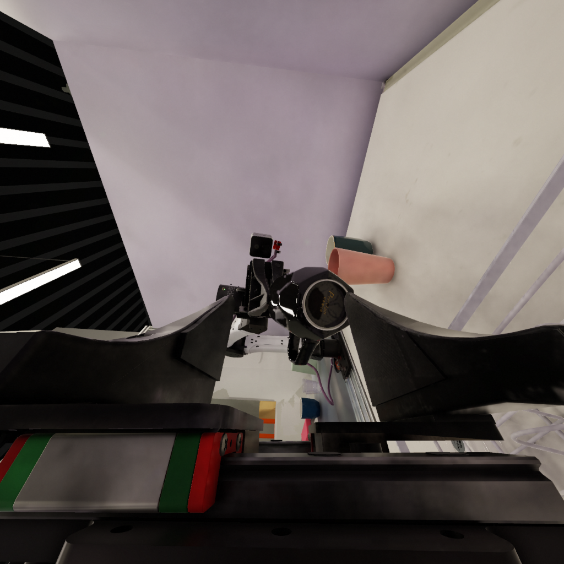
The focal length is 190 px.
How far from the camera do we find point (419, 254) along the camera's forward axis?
35.4cm

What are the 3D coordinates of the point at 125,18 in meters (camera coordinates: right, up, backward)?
(-0.335, 0.563, -0.412)

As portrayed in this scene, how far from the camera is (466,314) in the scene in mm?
148

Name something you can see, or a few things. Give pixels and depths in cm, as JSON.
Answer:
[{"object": "white wire dish rack", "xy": [507, 253], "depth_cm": 12.3}, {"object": "blue mug", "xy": [307, 410], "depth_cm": 87.4}, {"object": "black cup", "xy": [304, 299], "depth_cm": 16.9}, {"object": "pink cup", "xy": [347, 271], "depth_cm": 40.8}]

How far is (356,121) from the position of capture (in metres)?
0.61

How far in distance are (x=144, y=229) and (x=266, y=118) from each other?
0.62m

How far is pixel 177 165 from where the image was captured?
67.4 centimetres

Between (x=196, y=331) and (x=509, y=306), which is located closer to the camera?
(x=196, y=331)

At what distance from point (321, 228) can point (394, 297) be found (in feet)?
1.48

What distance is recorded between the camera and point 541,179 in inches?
7.72

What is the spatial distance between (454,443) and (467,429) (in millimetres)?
170

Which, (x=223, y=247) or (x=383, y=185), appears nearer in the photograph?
(x=383, y=185)

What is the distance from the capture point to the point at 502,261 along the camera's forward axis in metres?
0.13

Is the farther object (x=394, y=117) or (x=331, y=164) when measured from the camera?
(x=331, y=164)

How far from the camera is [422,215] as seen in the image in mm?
354

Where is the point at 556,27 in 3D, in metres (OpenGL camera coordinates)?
(0.274, 0.254, -0.193)

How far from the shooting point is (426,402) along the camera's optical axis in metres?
0.07

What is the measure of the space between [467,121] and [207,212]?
0.73 metres
